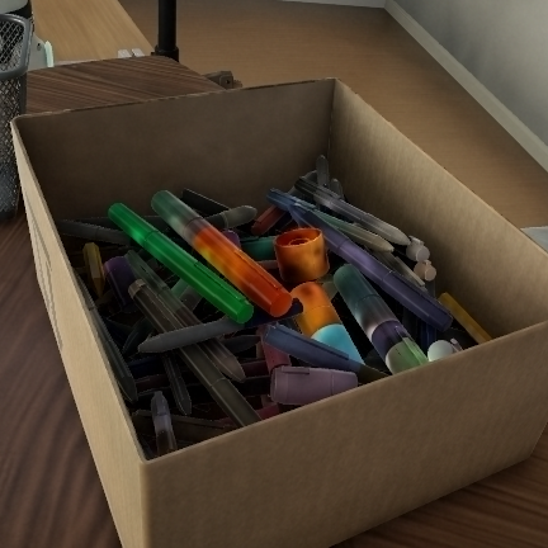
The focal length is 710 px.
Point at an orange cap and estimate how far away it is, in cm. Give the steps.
Location: (297, 249)
Opposite edges: (278, 260), (325, 250)
Size in pixels = √((325 − 278)² + (260 − 250)²) = 48 px
Physical size ≈ 2.5 cm
Depth = focal length × physical size ÷ size in pixels = 710 × 2.5 ÷ 48 = 37.0 cm
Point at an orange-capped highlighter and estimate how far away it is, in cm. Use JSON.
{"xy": [182, 220], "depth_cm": 36.5}
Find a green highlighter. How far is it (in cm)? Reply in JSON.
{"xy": [188, 273], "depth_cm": 33.2}
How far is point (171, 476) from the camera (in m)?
0.217
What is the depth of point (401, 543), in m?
0.315
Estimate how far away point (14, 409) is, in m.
0.347
